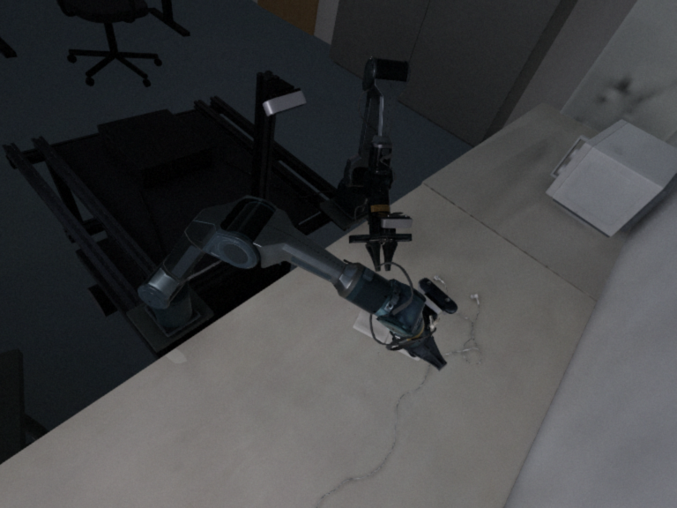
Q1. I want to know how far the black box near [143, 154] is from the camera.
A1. about 1096 mm

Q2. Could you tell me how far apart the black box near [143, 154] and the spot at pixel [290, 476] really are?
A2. about 945 mm

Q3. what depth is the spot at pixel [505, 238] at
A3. about 1298 mm

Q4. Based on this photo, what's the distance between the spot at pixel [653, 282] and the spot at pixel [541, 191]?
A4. about 731 mm

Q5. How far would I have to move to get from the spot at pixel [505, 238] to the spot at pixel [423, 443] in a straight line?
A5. about 793 mm

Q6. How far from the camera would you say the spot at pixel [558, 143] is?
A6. about 1904 mm

